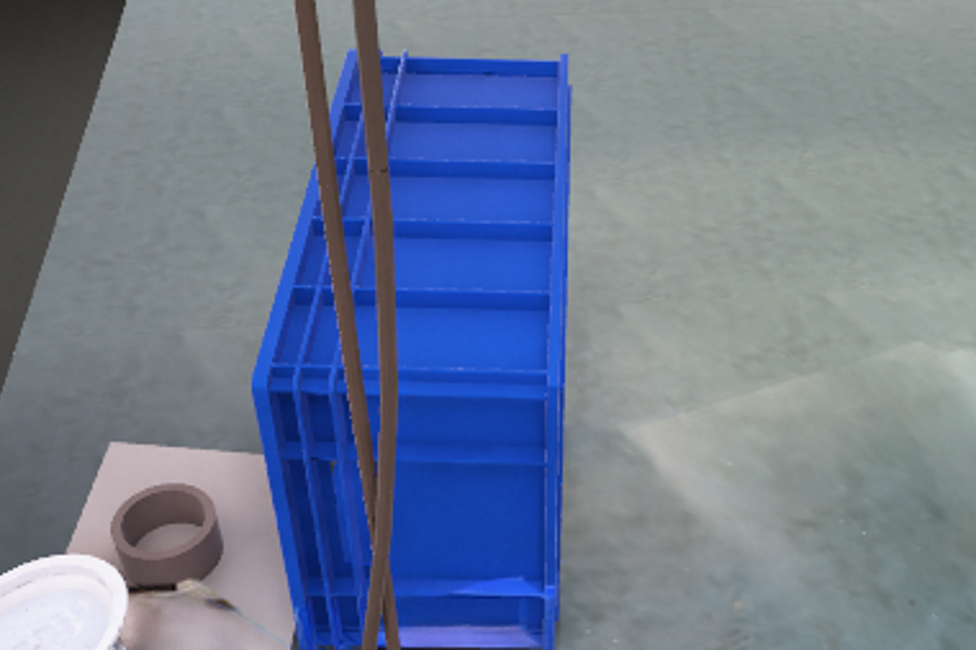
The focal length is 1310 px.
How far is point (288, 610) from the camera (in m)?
1.18
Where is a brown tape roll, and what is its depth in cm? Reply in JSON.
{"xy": [163, 497], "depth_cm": 123.4}
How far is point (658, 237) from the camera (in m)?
1.64
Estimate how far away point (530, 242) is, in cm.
110.1
